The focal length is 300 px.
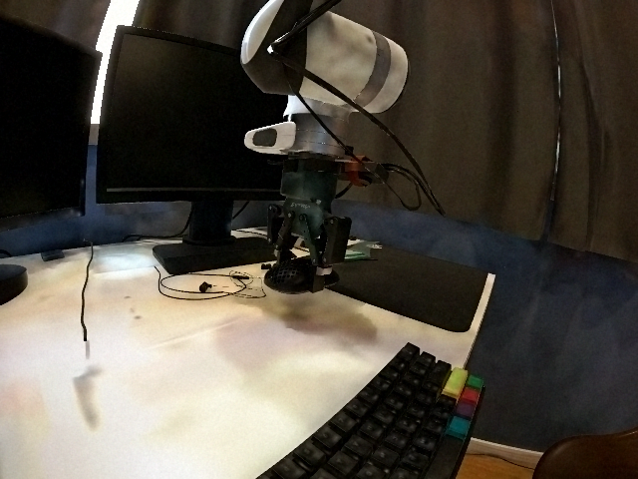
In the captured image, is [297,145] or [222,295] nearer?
[297,145]

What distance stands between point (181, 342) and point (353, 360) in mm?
197

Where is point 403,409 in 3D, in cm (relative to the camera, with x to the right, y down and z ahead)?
(6.7, 13.6, 20.4)

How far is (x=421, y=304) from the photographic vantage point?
0.482 m

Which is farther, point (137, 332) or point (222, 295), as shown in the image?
point (222, 295)

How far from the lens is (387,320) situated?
0.421 metres

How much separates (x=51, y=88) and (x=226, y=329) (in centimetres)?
52.6

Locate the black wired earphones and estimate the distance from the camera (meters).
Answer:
(205, 286), 0.445 meters

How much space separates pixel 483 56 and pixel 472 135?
266mm

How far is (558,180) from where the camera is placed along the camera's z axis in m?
0.589

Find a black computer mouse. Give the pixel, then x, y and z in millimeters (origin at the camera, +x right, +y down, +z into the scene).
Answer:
[283, 281], at (-46, 55, 378)

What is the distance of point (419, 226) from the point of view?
0.924 meters

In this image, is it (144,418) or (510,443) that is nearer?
(144,418)

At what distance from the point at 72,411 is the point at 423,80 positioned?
993mm

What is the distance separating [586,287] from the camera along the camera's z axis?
2.130 feet

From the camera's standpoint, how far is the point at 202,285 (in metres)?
0.437

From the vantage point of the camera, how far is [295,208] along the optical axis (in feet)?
1.291

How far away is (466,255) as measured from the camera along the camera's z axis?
85.6 cm

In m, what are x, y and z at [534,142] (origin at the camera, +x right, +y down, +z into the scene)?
(0.548, -0.247, 0.586)
